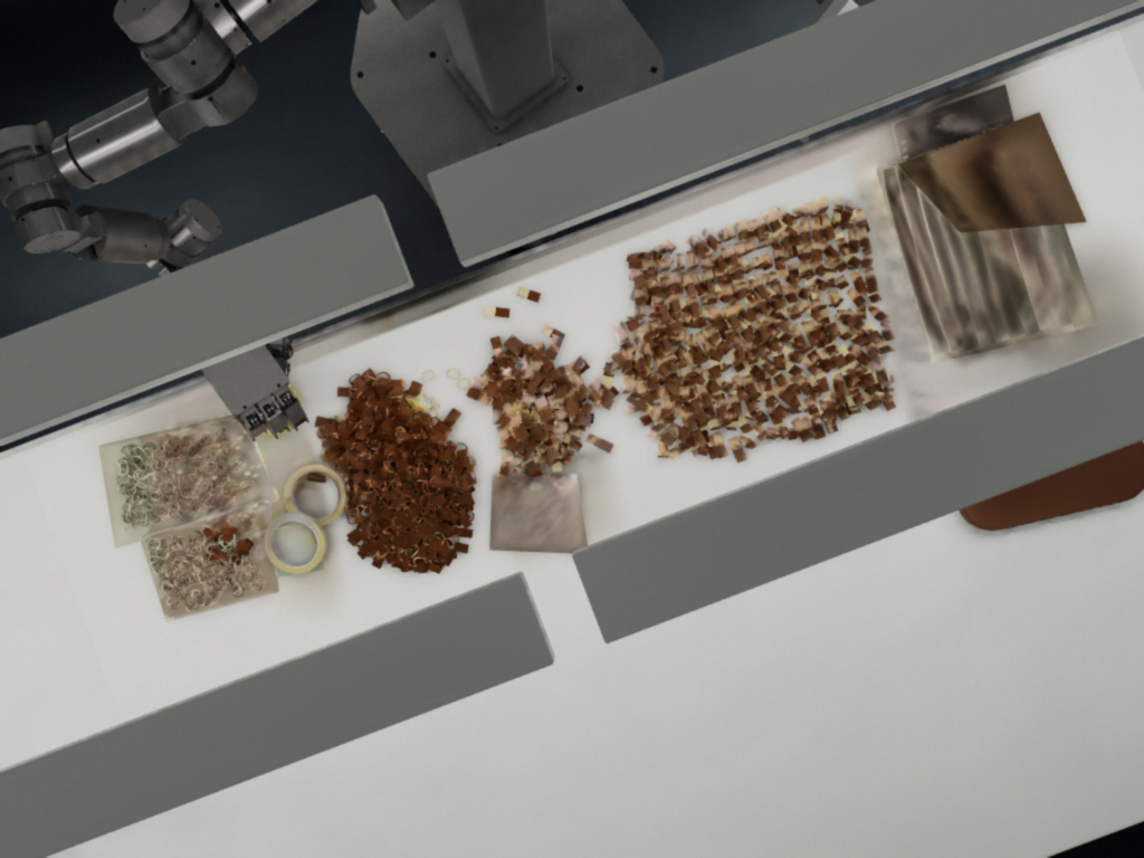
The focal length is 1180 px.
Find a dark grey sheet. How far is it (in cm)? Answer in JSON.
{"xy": [969, 123], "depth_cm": 189.7}
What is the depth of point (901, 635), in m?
1.896
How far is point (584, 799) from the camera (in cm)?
190.2
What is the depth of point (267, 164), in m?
2.673
